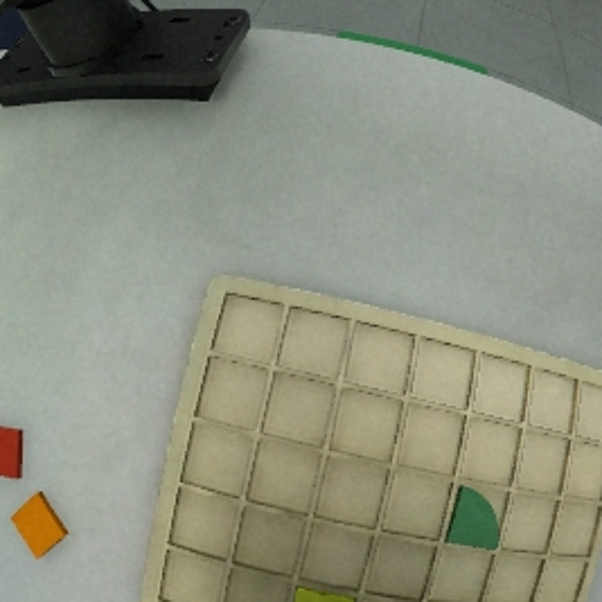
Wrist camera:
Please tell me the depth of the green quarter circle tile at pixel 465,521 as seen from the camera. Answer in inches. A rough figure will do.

6 inches

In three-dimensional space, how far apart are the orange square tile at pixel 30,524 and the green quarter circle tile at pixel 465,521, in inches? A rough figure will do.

8 inches

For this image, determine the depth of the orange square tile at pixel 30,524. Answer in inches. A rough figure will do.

6 inches

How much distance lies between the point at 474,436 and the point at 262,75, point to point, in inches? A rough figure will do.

9 inches

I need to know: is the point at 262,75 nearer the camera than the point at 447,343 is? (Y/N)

N

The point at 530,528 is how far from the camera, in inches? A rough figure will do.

6 inches

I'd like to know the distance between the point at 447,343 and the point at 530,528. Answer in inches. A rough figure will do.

4 inches

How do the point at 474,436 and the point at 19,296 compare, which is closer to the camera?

The point at 474,436

